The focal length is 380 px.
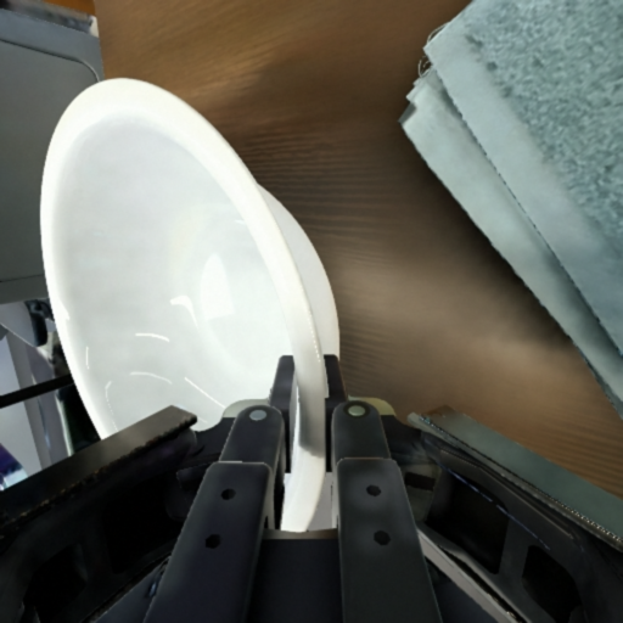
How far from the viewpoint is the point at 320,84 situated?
0.584 feet

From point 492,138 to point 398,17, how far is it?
0.072m

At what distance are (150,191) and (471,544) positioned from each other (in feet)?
0.676

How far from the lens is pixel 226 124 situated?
8.62 inches

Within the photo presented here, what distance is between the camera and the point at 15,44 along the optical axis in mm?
592

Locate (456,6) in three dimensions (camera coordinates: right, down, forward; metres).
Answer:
(0.053, -0.111, 0.138)

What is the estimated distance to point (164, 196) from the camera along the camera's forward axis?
0.208m

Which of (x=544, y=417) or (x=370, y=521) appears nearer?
(x=370, y=521)

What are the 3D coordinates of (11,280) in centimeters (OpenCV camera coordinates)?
(-52.0, -5.4, 65.7)

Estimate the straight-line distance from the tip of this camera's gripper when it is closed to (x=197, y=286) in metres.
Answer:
0.134

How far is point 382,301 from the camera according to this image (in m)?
0.184

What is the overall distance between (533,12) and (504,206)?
2.13 inches

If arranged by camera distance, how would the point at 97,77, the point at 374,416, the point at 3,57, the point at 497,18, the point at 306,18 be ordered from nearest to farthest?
1. the point at 374,416
2. the point at 497,18
3. the point at 306,18
4. the point at 3,57
5. the point at 97,77

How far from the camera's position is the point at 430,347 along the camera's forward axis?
174 millimetres

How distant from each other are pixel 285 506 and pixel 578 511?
95 mm

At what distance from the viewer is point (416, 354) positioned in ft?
0.588

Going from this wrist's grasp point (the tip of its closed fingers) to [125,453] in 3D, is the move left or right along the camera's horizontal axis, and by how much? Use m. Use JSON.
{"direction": "left", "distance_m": 0.037}

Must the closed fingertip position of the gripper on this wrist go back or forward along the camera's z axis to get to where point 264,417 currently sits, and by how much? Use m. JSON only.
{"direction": "back", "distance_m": 0.047}

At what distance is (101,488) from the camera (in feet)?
0.239

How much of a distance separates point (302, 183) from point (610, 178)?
5.11 inches

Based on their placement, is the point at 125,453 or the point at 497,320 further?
the point at 497,320

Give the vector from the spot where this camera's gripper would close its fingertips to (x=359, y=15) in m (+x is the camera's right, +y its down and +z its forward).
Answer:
(0.021, -0.151, 0.020)

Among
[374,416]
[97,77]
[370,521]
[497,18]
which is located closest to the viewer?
[370,521]

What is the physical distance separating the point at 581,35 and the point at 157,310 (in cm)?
24.3

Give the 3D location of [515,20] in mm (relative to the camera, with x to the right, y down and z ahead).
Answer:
(61, -87, 113)

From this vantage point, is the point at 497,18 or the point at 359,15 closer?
the point at 497,18

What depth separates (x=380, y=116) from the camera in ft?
0.539
